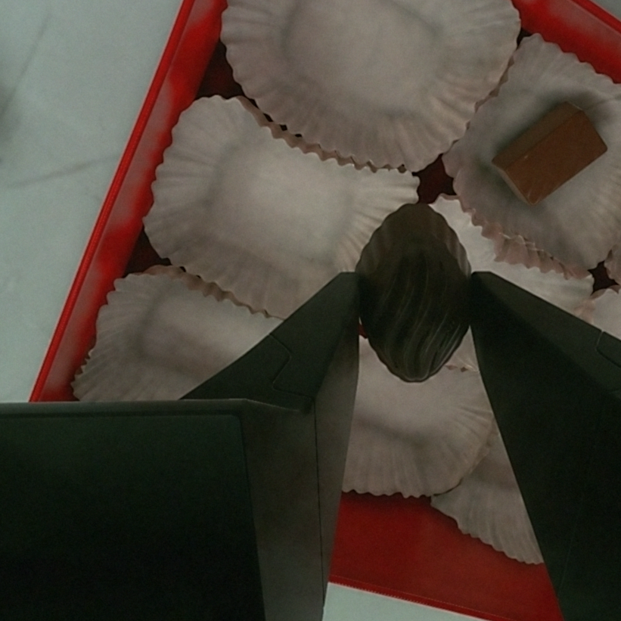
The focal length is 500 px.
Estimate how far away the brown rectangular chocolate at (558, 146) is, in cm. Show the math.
Real span ≈ 3.5 cm
Endpoints: (508, 185), (591, 122)
Span in the image = √((591 − 508)² + (185 − 122)²) = 104 px
Distance from the camera = focal length × real span ÷ span in the image = 500 × 3.5 ÷ 104 = 16.8 cm
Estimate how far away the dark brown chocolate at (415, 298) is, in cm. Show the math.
Real span ≈ 3.7 cm
Endpoints: (406, 203), (424, 381)
Span in the image = √((424 − 406)² + (381 − 203)²) = 179 px
Distance from the camera = focal length × real span ÷ span in the image = 500 × 3.7 ÷ 179 = 10.3 cm
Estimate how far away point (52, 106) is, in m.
0.173
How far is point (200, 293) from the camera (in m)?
0.200
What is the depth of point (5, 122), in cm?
17.3
